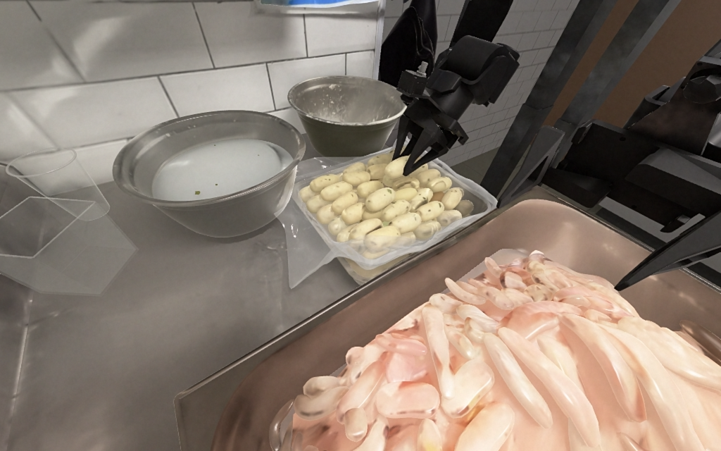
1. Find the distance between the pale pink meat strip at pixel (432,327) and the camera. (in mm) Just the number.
263
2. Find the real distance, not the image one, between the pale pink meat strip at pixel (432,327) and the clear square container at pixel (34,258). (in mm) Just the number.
440
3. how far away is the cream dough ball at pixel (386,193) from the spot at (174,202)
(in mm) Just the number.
286
